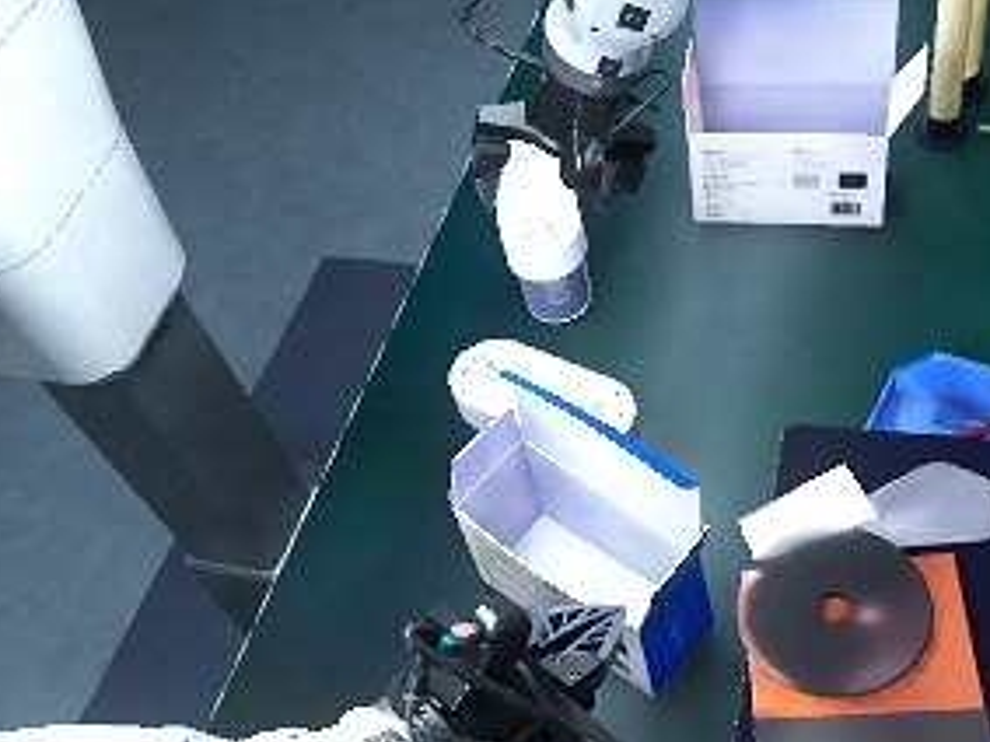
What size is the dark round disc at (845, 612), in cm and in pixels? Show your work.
Real span ≈ 11.0 cm
Opposite edges: (739, 612), (934, 612)
Apparent span = 934 - 739 = 195 px
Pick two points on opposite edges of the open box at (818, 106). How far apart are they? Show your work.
Real span ≈ 19.8 cm
Opposite edges: (685, 106), (913, 106)
Apparent span = 913 - 685 = 228 px
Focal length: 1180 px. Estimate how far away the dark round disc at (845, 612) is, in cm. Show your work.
Depth = focal length · real span / apparent span = 1180 · 11.0 / 195 = 66.6 cm
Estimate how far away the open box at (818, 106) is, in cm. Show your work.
Depth = focal length · real span / apparent span = 1180 · 19.8 / 228 = 102.5 cm
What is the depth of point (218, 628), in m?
1.85
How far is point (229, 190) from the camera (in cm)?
245.4
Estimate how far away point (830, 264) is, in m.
1.05
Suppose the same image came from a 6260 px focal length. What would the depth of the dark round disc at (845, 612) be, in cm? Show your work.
Depth = focal length · real span / apparent span = 6260 · 11.0 / 195 = 353.1 cm
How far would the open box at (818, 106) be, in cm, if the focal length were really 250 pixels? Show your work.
Depth = focal length · real span / apparent span = 250 · 19.8 / 228 = 21.7 cm
